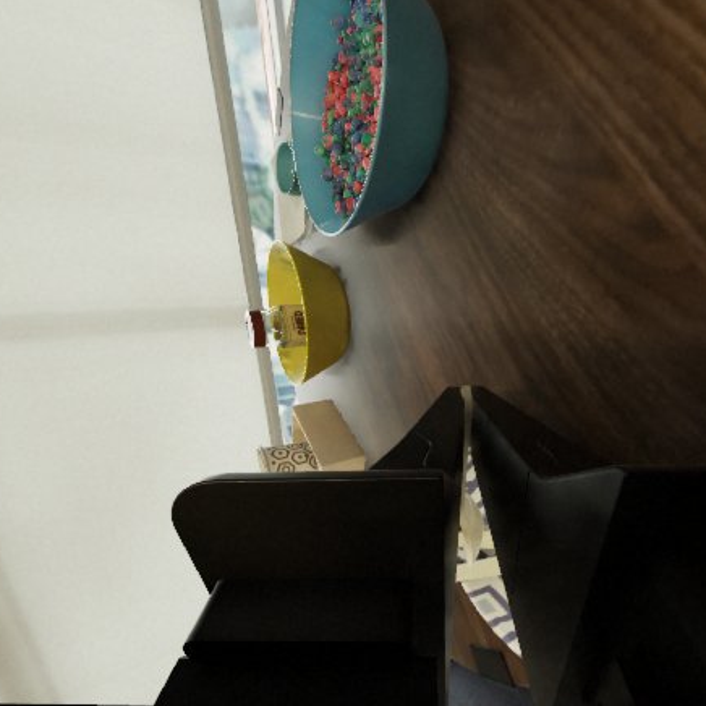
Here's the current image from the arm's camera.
* **farther object (the spot at pixel <693, 366> | the yellow bowl at <323, 334>):** yellow bowl at <323, 334>
* **farther object (the spot at pixel <506, 361> | the spot at pixel <335, 287>):** spot at pixel <335, 287>
* **farther object (the spot at pixel <608, 21> | the spot at pixel <360, 439>):** spot at pixel <360, 439>
* **farther object (the spot at pixel <410, 442> | the spot at pixel <467, 107>):** spot at pixel <467, 107>
* **the spot at pixel <335, 287> ↔ the yellow bowl at <323, 334> distance (meters):** 0.060
